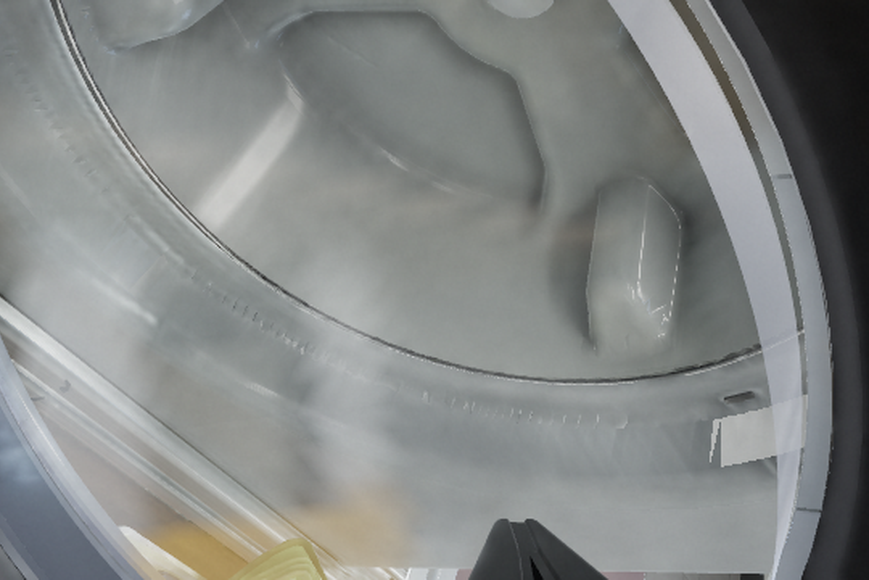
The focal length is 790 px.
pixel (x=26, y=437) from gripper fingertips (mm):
127
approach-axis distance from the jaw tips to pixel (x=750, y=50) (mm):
7
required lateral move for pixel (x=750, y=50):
right
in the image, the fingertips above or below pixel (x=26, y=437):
below
